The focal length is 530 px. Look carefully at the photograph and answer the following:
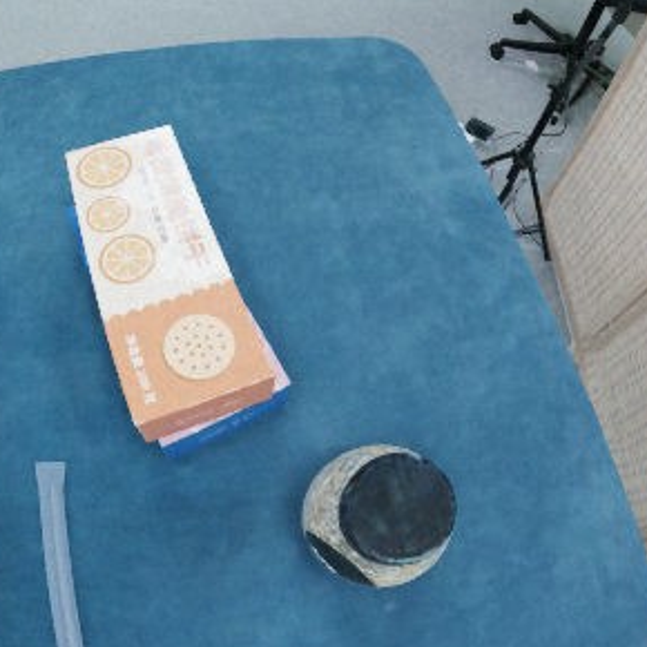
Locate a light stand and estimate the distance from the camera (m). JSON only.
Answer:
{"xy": [523, 159], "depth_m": 1.234}

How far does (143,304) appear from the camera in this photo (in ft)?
1.05

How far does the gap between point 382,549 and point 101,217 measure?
0.28 metres

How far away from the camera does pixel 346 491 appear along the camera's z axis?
0.29m

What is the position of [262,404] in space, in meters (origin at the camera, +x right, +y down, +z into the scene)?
(-0.042, 0.057, 0.361)

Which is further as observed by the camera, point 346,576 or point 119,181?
point 119,181

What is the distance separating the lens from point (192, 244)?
0.34m

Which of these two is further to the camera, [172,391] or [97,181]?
[97,181]

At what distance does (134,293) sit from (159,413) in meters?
0.08

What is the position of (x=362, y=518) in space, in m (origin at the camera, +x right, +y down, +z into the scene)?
(0.021, 0.109, 0.280)

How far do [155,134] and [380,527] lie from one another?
32.4 centimetres

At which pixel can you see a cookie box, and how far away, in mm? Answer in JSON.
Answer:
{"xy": [233, 422], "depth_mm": 359}

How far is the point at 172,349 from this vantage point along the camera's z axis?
1.014 feet

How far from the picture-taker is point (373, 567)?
0.943ft

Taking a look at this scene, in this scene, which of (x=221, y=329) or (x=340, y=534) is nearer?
(x=340, y=534)

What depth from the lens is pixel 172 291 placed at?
1.069ft

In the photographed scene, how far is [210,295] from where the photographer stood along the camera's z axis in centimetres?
32.9

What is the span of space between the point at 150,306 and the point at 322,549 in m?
0.18

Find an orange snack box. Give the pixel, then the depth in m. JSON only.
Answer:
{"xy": [184, 378], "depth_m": 0.302}

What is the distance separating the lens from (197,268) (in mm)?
335
